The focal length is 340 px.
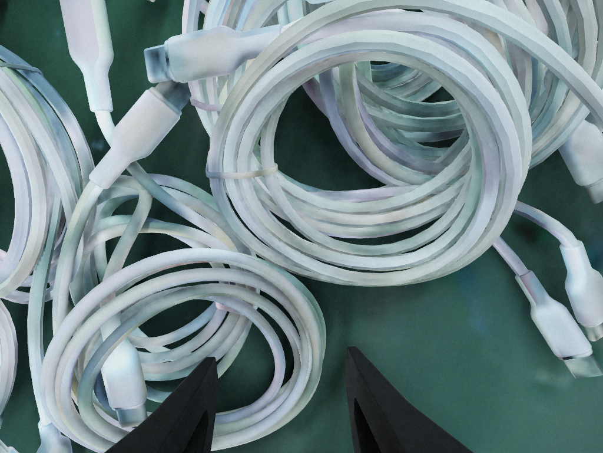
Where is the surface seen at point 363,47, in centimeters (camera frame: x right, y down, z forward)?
(1.2, -3.5, 6.6)

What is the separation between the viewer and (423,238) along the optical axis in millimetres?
97

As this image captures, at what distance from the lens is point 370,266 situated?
101mm

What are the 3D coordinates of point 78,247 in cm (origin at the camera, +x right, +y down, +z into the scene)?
(-6.4, 0.6, 9.6)

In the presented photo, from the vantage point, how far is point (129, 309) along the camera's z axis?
0.092 m

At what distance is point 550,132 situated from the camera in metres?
0.093

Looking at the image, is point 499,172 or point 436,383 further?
point 436,383

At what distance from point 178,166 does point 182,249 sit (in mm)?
49

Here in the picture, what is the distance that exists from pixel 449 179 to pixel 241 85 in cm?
6.0

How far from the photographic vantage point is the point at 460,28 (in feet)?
0.211

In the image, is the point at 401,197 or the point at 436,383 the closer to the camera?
the point at 401,197

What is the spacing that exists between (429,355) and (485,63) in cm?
9.7

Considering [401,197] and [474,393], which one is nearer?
[401,197]

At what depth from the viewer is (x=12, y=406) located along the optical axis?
138mm

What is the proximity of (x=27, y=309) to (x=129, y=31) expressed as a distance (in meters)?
0.114

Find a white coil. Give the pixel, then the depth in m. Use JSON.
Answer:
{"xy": [83, 353], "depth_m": 0.094}

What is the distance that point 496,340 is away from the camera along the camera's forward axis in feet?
0.392

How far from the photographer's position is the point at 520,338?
11.9 cm
